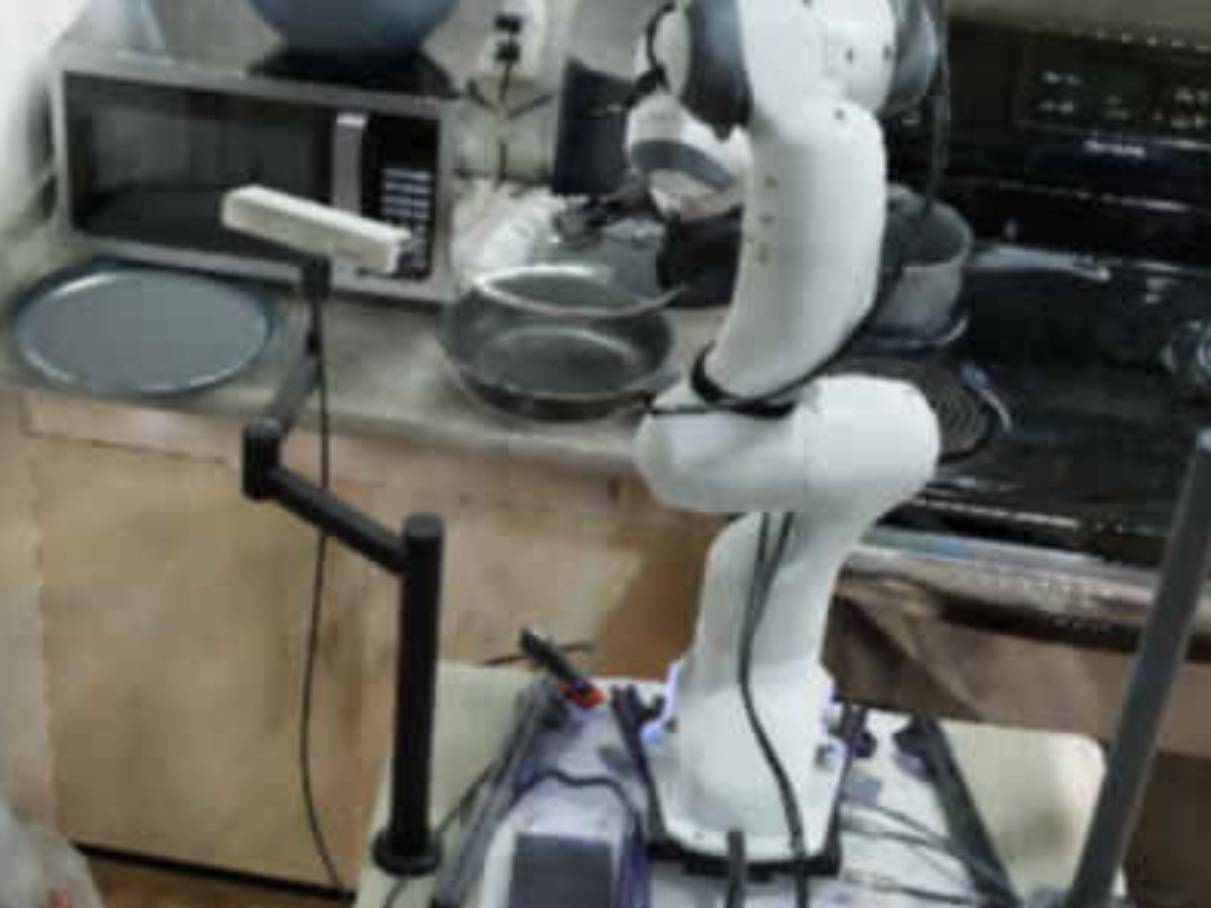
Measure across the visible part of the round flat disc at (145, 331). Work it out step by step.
Real size ≈ 31.3 cm
Opposite edges: (9, 312), (272, 349)
Size in the image = √((272 − 9)² + (349 − 312)²) = 266 px
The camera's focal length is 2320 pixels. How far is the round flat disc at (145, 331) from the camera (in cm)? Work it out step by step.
Distance = focal length × real size ÷ size in the image = 2320 × 31.3 ÷ 266 = 273.0 cm
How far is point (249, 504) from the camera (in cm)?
270.3
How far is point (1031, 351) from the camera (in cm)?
263.7
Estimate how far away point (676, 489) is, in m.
1.917
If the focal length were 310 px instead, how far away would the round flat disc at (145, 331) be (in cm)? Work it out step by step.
Distance = focal length × real size ÷ size in the image = 310 × 31.3 ÷ 266 = 36.5 cm
